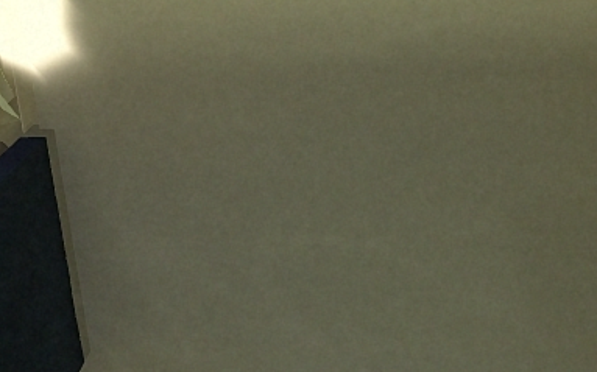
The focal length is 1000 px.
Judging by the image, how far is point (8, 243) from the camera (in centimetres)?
7.1

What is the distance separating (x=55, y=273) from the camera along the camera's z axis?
80mm

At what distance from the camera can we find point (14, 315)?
7.2cm

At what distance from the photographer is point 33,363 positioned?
0.246ft

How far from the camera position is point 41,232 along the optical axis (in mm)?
78
